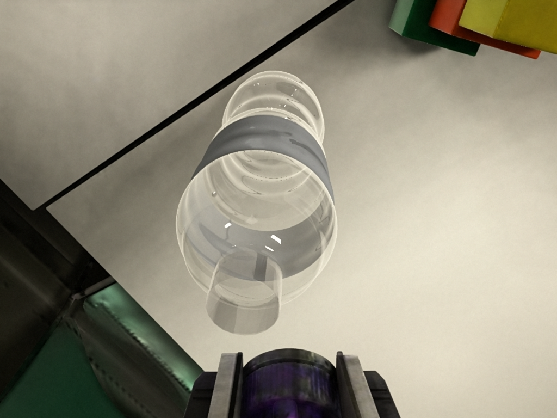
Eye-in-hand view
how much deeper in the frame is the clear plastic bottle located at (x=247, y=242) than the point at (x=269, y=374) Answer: 4.3 cm
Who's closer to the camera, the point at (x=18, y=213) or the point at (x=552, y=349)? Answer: the point at (x=552, y=349)
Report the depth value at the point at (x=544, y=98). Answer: 35.3 cm
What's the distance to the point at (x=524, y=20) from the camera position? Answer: 19.2 cm
